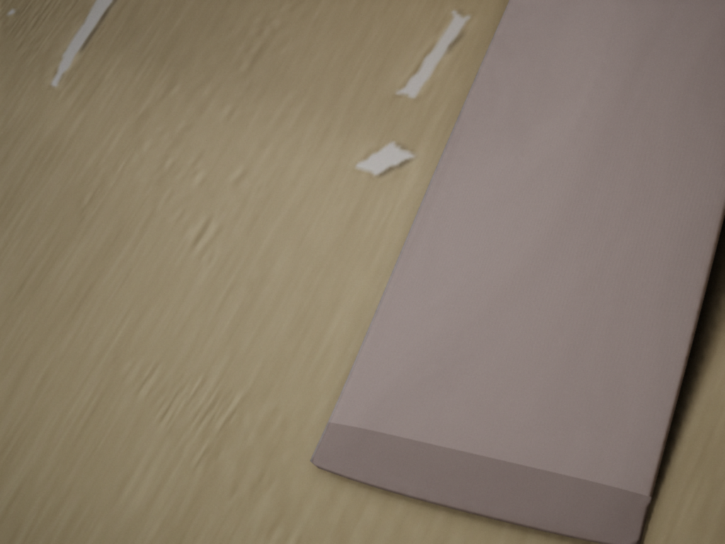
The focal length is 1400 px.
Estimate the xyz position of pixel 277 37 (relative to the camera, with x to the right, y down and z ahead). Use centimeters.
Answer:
(-2.5, -6.8, 40.6)

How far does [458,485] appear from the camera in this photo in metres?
0.309

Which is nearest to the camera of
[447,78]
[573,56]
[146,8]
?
[573,56]

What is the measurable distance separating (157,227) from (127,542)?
91mm

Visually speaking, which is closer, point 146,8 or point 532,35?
point 532,35

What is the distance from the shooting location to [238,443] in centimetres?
33.9

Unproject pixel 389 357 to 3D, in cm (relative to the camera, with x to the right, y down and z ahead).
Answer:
(0.6, 2.0, 33.3)

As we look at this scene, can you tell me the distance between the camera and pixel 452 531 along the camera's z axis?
0.307m

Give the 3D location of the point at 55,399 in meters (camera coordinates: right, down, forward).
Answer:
(-0.080, 0.033, 0.367)

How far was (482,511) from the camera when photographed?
0.997ft

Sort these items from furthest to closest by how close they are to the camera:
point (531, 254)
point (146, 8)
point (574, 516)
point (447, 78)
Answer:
1. point (146, 8)
2. point (447, 78)
3. point (531, 254)
4. point (574, 516)

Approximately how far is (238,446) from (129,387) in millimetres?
39

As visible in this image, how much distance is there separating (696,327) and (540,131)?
0.222 feet

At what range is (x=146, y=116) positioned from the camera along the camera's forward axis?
0.409 meters

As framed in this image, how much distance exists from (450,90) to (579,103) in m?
0.045

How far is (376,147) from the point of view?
1.216ft

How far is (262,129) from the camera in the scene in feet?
1.277

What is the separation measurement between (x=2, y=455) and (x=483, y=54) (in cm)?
16.4

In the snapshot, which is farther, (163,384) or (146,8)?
(146,8)

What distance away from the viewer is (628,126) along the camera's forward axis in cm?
32.8

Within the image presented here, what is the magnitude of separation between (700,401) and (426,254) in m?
0.078

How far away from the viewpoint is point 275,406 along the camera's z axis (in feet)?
1.117

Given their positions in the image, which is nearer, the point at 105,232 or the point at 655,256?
the point at 655,256
